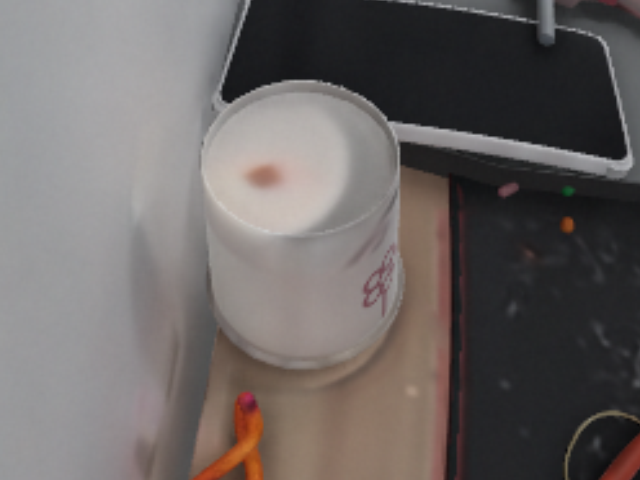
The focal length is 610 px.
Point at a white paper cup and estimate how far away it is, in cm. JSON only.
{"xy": [321, 156], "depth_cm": 15.3}
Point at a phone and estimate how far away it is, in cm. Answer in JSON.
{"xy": [512, 91], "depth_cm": 21.0}
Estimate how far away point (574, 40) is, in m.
0.22
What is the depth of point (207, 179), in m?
0.15
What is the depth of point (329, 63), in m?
0.22
